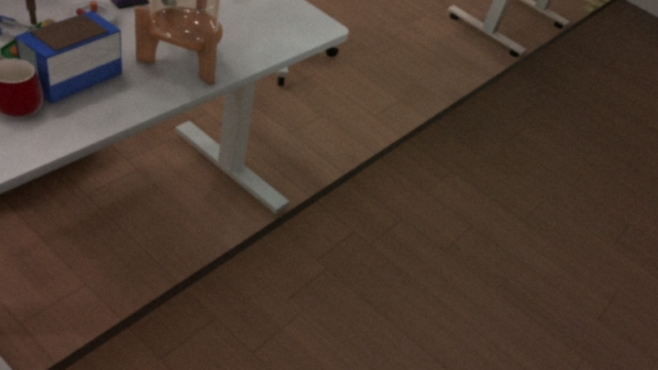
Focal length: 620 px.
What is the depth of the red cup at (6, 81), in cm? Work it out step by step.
Real span ≈ 11.1 cm
Endpoints: (6, 59), (6, 115)
Span in pixels = 115 − 59 = 56 px
Depth = focal length × real span ÷ span in pixels = 620 × 11.1 ÷ 56 = 122.9 cm
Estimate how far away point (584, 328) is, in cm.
220.8
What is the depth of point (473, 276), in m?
2.25
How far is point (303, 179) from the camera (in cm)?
238.4
